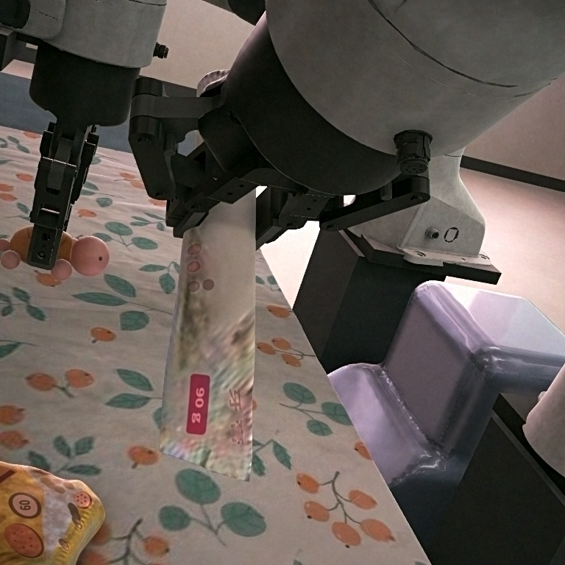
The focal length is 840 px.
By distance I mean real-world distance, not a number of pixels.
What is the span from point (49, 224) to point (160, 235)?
0.333 meters

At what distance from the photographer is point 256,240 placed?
41.5 cm

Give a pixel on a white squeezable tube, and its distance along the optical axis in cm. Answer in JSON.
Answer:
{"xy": [207, 377], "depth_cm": 38.7}

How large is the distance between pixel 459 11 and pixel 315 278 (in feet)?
3.363

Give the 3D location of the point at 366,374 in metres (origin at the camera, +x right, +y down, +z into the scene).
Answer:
(0.109, 0.118, 1.087)

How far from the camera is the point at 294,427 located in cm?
67.6

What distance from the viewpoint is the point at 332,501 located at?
0.603 m

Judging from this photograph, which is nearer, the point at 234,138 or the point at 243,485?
the point at 234,138

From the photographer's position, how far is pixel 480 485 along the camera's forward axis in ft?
2.637

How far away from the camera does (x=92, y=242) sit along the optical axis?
2.234 feet

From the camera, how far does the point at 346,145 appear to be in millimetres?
269

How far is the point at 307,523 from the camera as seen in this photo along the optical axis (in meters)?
0.572

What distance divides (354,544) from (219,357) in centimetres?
24.0

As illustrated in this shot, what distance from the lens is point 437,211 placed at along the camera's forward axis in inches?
44.03

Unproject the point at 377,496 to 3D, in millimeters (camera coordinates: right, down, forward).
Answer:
(70, 159, 625)

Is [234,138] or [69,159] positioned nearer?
[234,138]

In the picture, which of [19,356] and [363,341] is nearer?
[19,356]

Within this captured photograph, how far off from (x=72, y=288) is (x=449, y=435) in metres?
0.444
